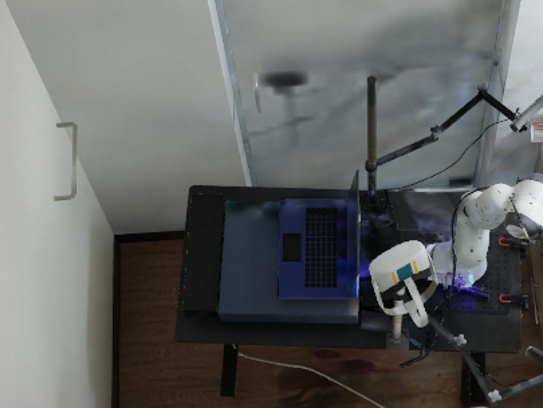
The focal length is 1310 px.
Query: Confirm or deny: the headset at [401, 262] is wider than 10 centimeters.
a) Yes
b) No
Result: a)
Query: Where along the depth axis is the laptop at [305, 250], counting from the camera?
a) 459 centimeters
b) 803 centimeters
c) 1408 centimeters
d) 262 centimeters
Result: a)
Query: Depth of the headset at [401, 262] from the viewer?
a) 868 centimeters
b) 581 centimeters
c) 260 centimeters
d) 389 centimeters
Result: d)
